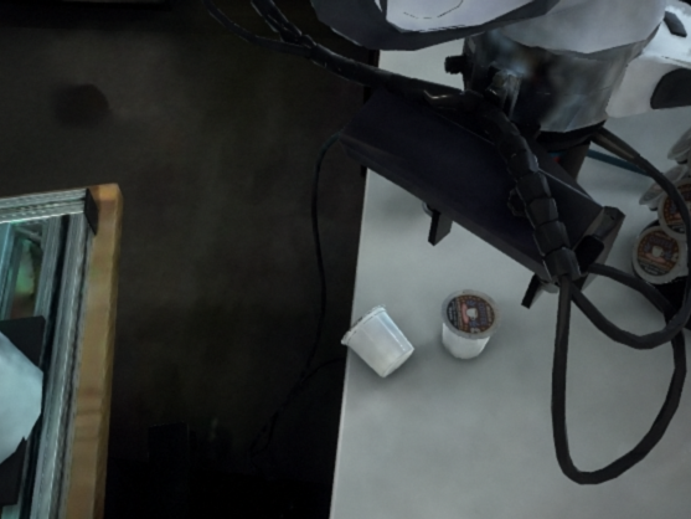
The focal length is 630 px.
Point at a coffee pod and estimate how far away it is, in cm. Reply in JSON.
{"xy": [460, 324], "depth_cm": 52.7}
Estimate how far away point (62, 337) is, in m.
0.58
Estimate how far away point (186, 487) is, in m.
1.27
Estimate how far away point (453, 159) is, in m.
0.31
